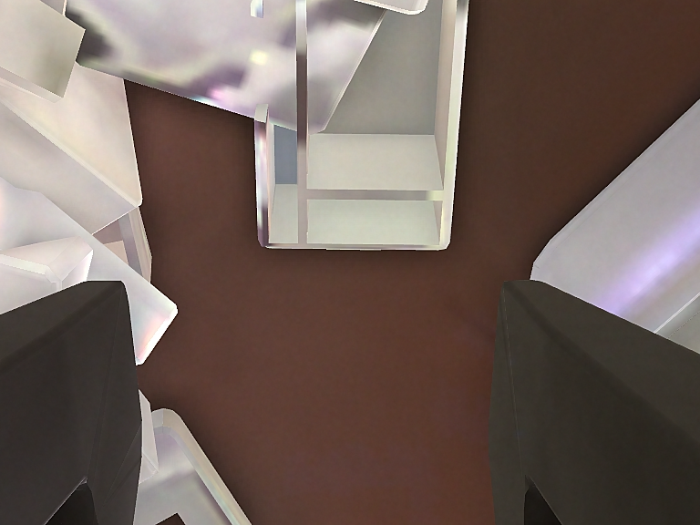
Operator: What is the depth value of the point at (673,253)?
Robot: approx. 3.8 in
Operator: how far away is the point at (353,136) from the camera in this shot
Robot: approx. 4.1 in
Operator: Need depth of the point at (674,274) from the camera.
Robot: approx. 3.8 in
Operator: the depth at the point at (151,41)?
Robot: approx. 3.5 in
Operator: Which is closer: the point at (53,294), the point at (263,81)?
Robot: the point at (53,294)
Operator: Give me the range from the camera to the point at (120,143).
Robot: approx. 3.5 in
Operator: How far would I have to move to get from the point at (263,81) to the point at (53,294) in a straight line?
Robot: approx. 1.3 in
